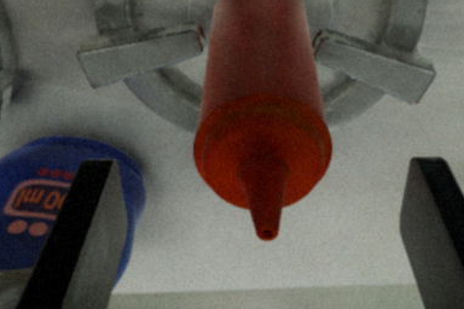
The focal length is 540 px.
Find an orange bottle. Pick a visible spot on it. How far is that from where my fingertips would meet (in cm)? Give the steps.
Where the fingertips would meet: at (261, 173), depth ≈ 12.2 cm
Orange bottle: at (251, 144), depth ≈ 12.5 cm
Ahead = object depth − fingertip depth = 12.5 − 12.2 = 0.3 cm
Right of the fingertips ≈ -0.2 cm
Down from the fingertips ≈ -0.6 cm
Total distance = √(ahead² + right² + down²) = √(0.3² + (-0.2)² + (-0.6)²) = 0.7 cm
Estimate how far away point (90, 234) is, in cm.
9.5
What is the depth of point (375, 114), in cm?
24.9
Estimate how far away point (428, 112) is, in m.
0.249
